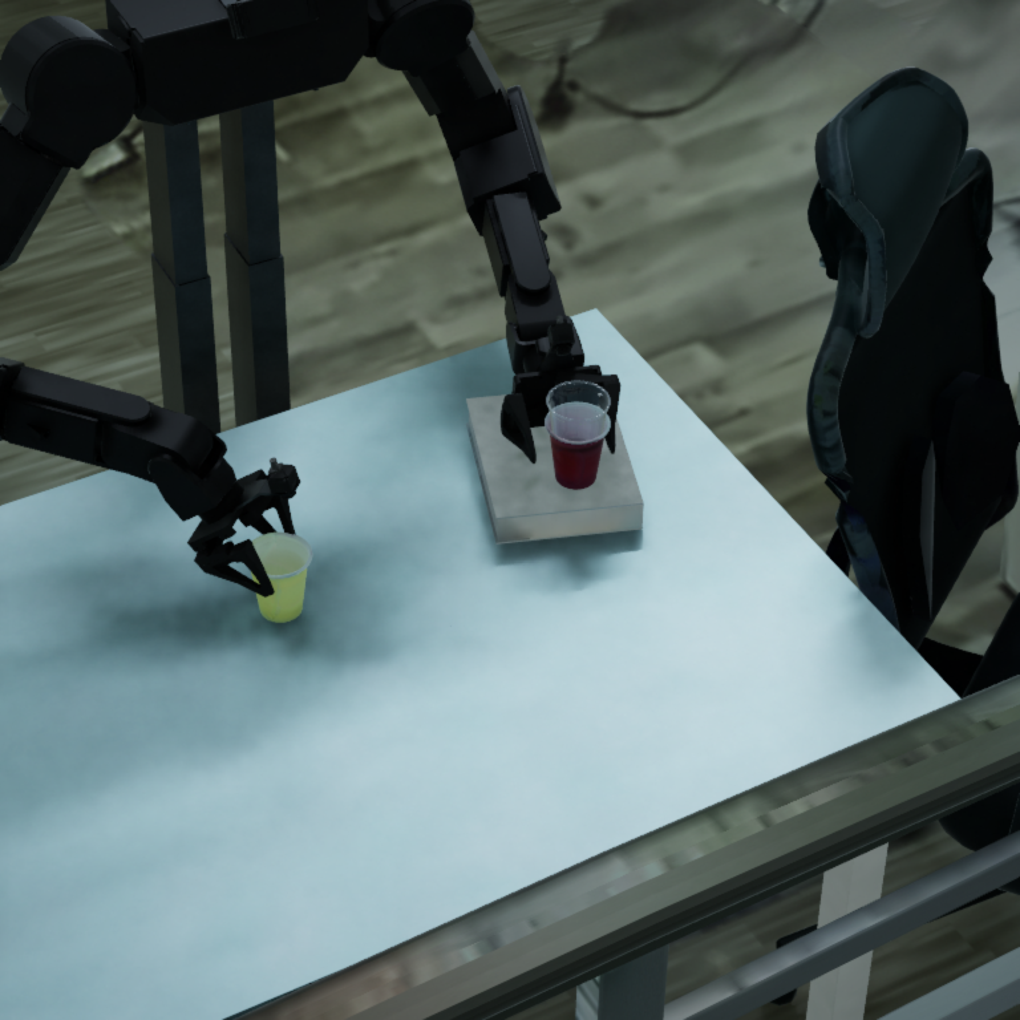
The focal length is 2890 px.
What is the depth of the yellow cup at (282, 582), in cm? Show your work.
Physical size ≈ 9.9 cm
Opposite edges: (282, 532), (282, 622)
Size in the image = 622 − 532 = 90 px
Distance from the camera = focal length × physical size ÷ size in the image = 2890 × 9.9 ÷ 90 = 317.9 cm
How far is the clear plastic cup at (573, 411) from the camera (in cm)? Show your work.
Physical size ≈ 6.5 cm
Opposite edges: (549, 411), (607, 411)
Size in the image = 607 − 549 = 58 px
Distance from the camera = focal length × physical size ÷ size in the image = 2890 × 6.5 ÷ 58 = 323.9 cm
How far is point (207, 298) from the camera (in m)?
3.430
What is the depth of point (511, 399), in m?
3.271
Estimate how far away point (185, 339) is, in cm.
345.2
